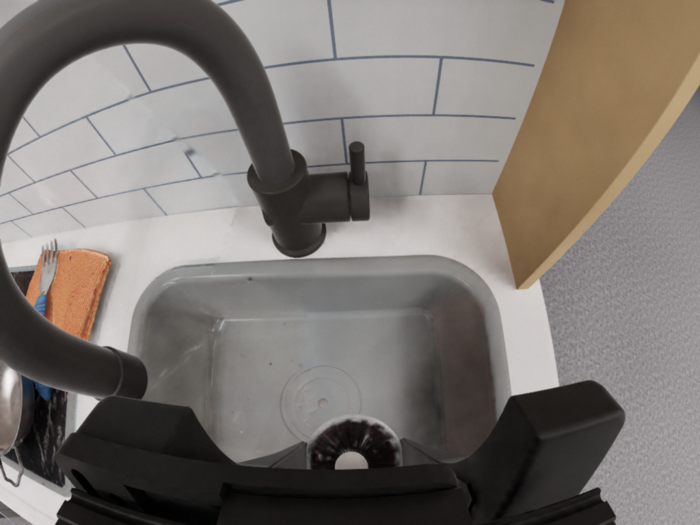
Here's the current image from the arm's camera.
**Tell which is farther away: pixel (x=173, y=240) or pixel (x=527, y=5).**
Pixel (x=173, y=240)

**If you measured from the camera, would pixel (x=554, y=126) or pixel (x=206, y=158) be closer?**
Pixel (x=554, y=126)

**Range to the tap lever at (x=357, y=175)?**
About 16.8 cm

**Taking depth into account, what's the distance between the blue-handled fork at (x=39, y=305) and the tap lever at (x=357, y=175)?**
About 26.7 cm

